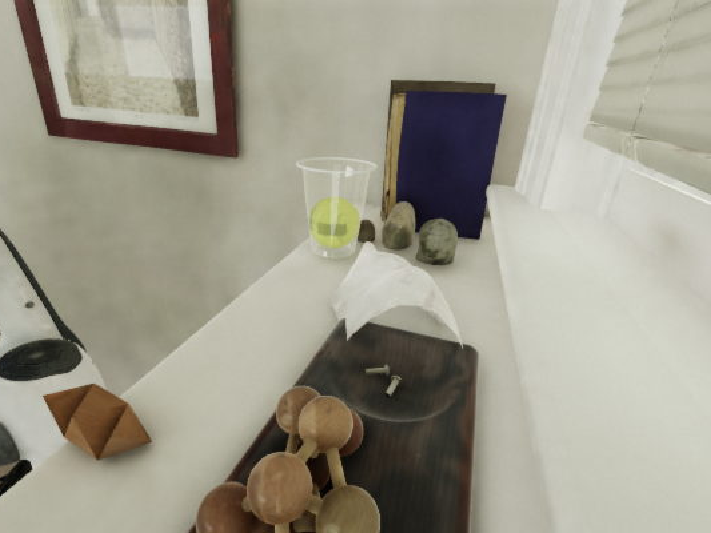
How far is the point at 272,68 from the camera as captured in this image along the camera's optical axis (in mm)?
677

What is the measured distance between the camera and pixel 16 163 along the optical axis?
911mm

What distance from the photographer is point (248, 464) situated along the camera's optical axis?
0.186 m

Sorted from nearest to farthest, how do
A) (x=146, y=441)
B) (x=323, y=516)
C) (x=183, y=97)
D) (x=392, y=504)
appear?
(x=323, y=516)
(x=392, y=504)
(x=146, y=441)
(x=183, y=97)

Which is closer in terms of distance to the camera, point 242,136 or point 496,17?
point 496,17

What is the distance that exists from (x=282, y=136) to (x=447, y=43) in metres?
0.324

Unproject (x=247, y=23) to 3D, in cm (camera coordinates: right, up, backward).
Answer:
(-18.8, 42.3, -65.8)

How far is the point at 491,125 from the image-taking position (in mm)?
512

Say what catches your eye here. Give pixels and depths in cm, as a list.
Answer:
- clear plastic cup (328,201): 43.6 cm
- small stone (403,225): 50.2 cm
- white crumpled sheet (384,289): 29.3 cm

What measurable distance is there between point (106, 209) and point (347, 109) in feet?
2.094

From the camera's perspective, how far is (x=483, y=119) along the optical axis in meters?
0.511

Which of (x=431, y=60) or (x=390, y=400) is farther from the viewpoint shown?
(x=431, y=60)

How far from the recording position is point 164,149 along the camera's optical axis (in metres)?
0.794

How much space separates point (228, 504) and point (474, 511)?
0.395 ft

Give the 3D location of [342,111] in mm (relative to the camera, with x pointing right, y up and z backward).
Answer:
(-24, 275, -675)

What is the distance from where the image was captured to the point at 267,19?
64.8cm

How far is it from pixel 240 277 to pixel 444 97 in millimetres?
584

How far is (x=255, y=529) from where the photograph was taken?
0.472 ft
